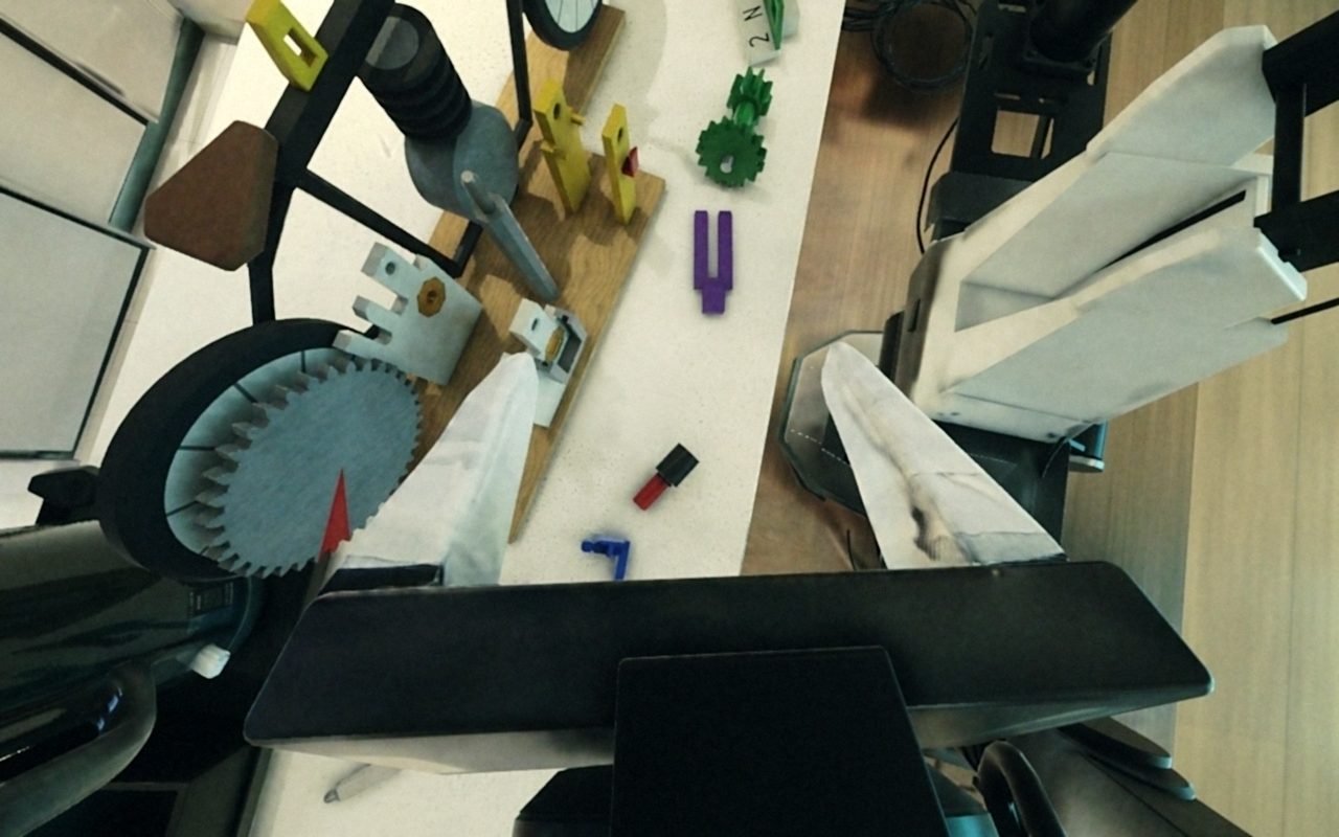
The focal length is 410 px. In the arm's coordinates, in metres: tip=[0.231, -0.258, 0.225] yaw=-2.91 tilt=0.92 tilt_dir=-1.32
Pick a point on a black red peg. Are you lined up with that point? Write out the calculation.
Black red peg: pixel (675, 459)
Spot straight below the gripper: (670, 431)
Gap right in the picture: about 0.003 m
Gap up in the picture: about -0.027 m
Picture right, in the arm's axes = (cos(yaw), sin(yaw)) = (cos(-2.91), sin(-2.91)) = (-0.973, -0.230)
Picture up, in the arm's axes = (-sin(yaw), cos(yaw)) = (0.230, -0.973)
Move = gap right * picture right + gap up * picture up = 0.003 * (-0.973, -0.230) + (-0.027) * (0.230, -0.973) = (-0.009, 0.026) m
Goal = tip + move = (0.231, -0.258) + (-0.009, 0.026) = (0.222, -0.232) m
Distance to move = sqrt((-0.009)^2 + 0.026^2) = 0.028 m
Lined up (within 0.02 m)? 0.028 >= 0.02, so no
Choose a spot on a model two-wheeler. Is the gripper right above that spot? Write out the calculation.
Model two-wheeler: pixel (529, 231)
Spot straight below the gripper: (670, 431)
Gap right in the picture: about -0.128 m
Gap up in the picture: about 0.192 m
Picture right, in the arm's axes = (cos(yaw), sin(yaw)) = (cos(-2.91), sin(-2.91)) = (-0.973, -0.230)
Picture up, in the arm's axes = (-sin(yaw), cos(yaw)) = (0.230, -0.973)
Move = gap right * picture right + gap up * picture up = -0.128 * (-0.973, -0.230) + 0.192 * (0.230, -0.973) = (0.169, -0.157) m
Goal = tip + move = (0.231, -0.258) + (0.169, -0.157) = (0.400, -0.415) m
Distance to move = sqrt(0.169^2 + (-0.157)^2) = 0.231 m
Lined up (within 0.02 m)? 0.231 >= 0.02, so no
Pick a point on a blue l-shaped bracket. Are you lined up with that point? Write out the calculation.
Blue l-shaped bracket: pixel (618, 548)
Spot straight below the gripper: (670, 431)
Gap right in the picture: about -0.047 m
Gap up in the picture: about -0.102 m
Picture right, in the arm's axes = (cos(yaw), sin(yaw)) = (cos(-2.91), sin(-2.91)) = (-0.973, -0.230)
Picture up, in the arm's axes = (-sin(yaw), cos(yaw)) = (0.230, -0.973)
Move = gap right * picture right + gap up * picture up = -0.047 * (-0.973, -0.230) + (-0.102) * (0.230, -0.973) = (0.022, 0.110) m
Goal = tip + move = (0.231, -0.258) + (0.022, 0.110) = (0.253, -0.148) m
Distance to move = sqrt(0.022^2 + 0.110^2) = 0.112 m
Lined up (within 0.02 m)? 0.112 >= 0.02, so no
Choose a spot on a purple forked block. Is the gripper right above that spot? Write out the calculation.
Purple forked block: pixel (713, 288)
Spot straight below the gripper: (670, 431)
Gap right in the picture: about 0.045 m
Gap up in the picture: about 0.134 m
Picture right, in the arm's axes = (cos(yaw), sin(yaw)) = (cos(-2.91), sin(-2.91)) = (-0.973, -0.230)
Picture up, in the arm's axes = (-sin(yaw), cos(yaw)) = (0.230, -0.973)
Move = gap right * picture right + gap up * picture up = 0.045 * (-0.973, -0.230) + 0.134 * (0.230, -0.973) = (-0.013, -0.141) m
Goal = tip + move = (0.231, -0.258) + (-0.013, -0.141) = (0.218, -0.399) m
Distance to move = sqrt((-0.013)^2 + (-0.141)^2) = 0.142 m
Lined up (within 0.02 m)? 0.142 >= 0.02, so no
